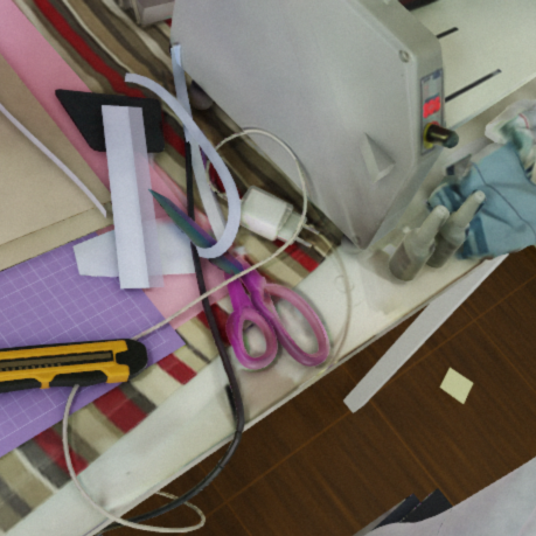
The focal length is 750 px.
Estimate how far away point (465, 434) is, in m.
1.953
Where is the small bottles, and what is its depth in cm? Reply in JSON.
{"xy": [403, 260], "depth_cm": 73.7}
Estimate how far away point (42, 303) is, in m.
0.598
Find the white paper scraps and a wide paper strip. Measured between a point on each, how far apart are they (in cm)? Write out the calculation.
White paper scraps: at (96, 251), depth ~ 63.8 cm
Wide paper strip: at (130, 122), depth ~ 69.9 cm
Offset across the image ~ 12.4 cm
Depth offset = 69.9 - 63.8 = 6.1 cm
Distance = sqrt(offset across the image**2 + depth offset**2) = sqrt(12.4**2 + 6.1**2) = 13.8 cm
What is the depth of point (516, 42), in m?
0.773
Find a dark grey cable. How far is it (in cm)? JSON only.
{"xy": [223, 459], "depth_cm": 60.9}
